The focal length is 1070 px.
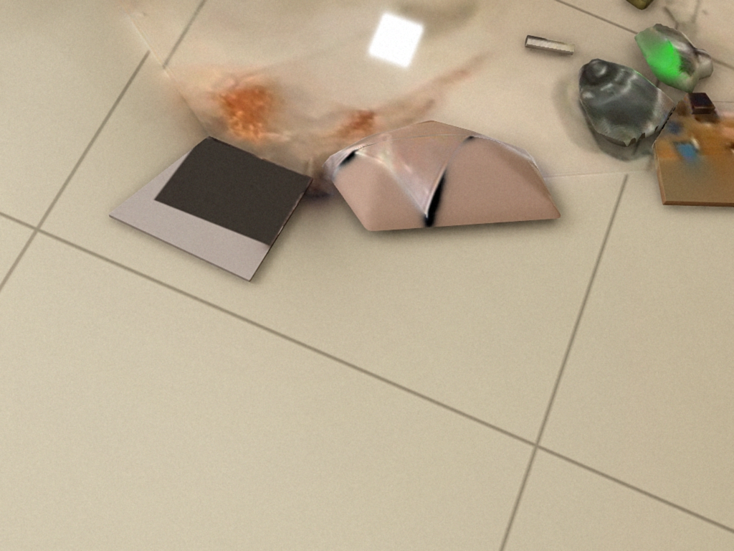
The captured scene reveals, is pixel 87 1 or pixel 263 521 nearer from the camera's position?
pixel 263 521

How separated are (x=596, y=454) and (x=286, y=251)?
275 mm

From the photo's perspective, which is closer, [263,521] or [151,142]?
[263,521]

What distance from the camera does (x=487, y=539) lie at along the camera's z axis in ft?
2.45

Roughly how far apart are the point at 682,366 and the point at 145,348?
40.7 centimetres

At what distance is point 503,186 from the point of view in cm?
84.6

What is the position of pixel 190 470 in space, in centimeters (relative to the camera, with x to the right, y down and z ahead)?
(-12.1, 13.4, 73.8)

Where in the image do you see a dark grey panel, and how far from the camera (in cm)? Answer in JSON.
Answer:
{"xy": [244, 210], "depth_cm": 82.3}

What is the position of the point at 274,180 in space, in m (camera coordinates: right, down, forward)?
(-0.072, -0.074, 0.837)

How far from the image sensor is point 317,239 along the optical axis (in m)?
0.83

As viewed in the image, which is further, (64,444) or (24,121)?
(24,121)

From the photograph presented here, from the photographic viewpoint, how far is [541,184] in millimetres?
860

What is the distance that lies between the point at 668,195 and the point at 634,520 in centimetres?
27.2

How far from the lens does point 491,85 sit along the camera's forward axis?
2.995ft

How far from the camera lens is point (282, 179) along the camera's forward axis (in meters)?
0.84

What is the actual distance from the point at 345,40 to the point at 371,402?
32.0cm

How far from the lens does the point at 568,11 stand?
0.96 m

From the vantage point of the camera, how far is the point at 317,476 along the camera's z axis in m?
0.75
